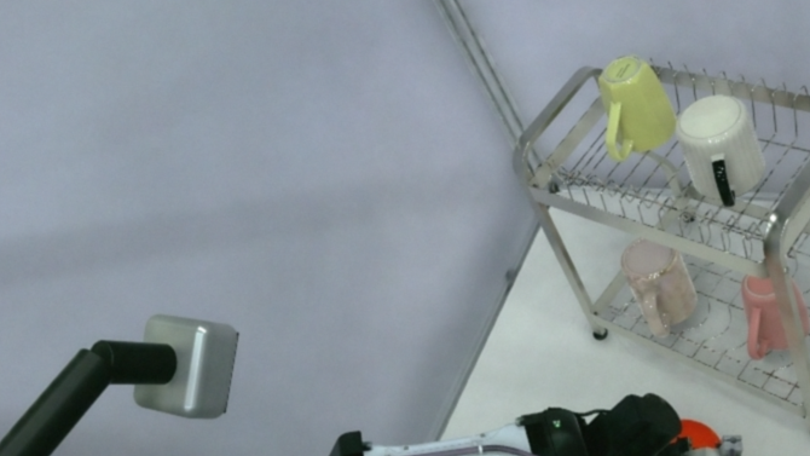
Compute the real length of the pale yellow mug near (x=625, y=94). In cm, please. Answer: approx. 12.8 cm
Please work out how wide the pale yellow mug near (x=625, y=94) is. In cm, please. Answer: approx. 8.2 cm
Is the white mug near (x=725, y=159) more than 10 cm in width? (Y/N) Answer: N
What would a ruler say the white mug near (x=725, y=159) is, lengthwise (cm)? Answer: approx. 12.7 cm
